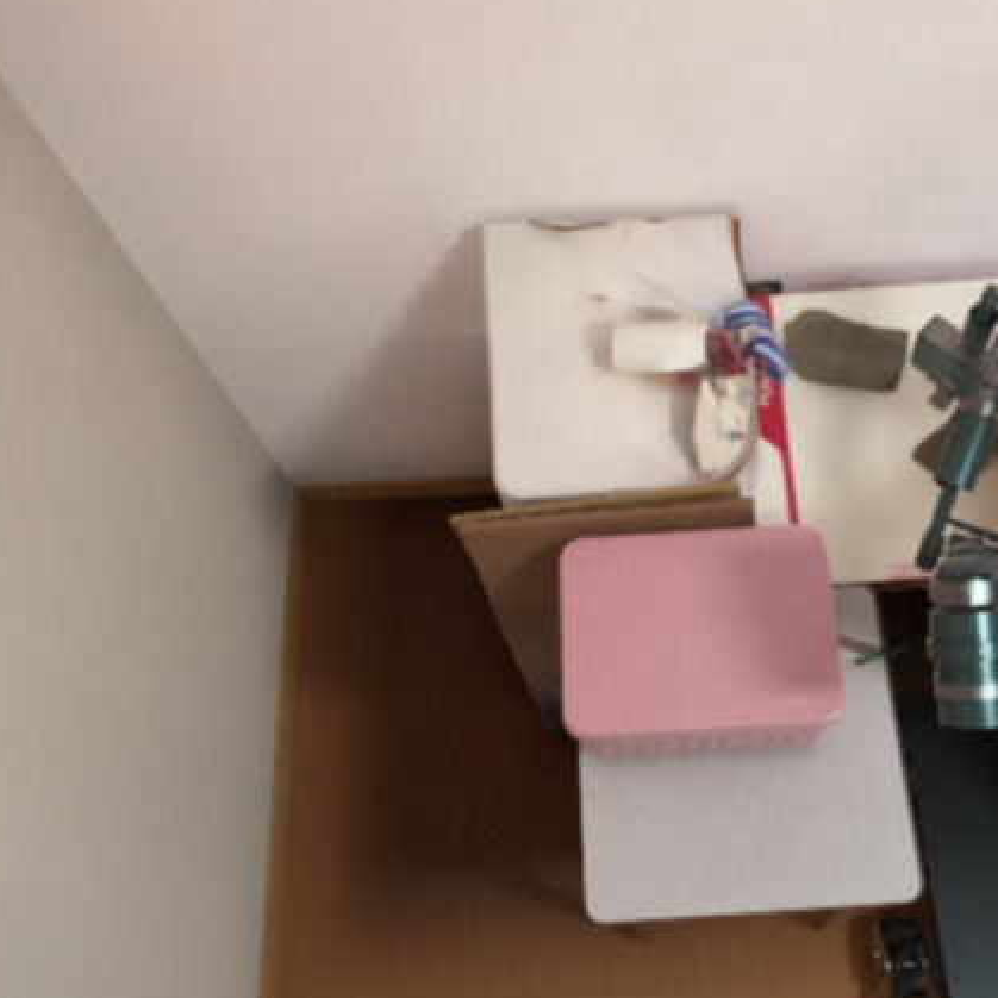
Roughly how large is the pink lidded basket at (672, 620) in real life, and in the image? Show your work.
True size ≈ 35.5 cm
Edges: (562, 640), (835, 624)
Size in the image = √((835 − 562)² + (640 − 624)²) = 273 px
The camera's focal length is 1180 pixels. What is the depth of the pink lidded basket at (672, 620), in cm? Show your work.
Distance = focal length × true size ÷ size in the image = 1180 × 35.5 ÷ 273 = 153.4 cm
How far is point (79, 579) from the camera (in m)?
1.676
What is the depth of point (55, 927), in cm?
153.6
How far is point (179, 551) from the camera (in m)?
2.034
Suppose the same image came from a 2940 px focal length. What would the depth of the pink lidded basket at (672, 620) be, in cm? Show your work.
Distance = focal length × true size ÷ size in the image = 2940 × 35.5 ÷ 273 = 382.3 cm
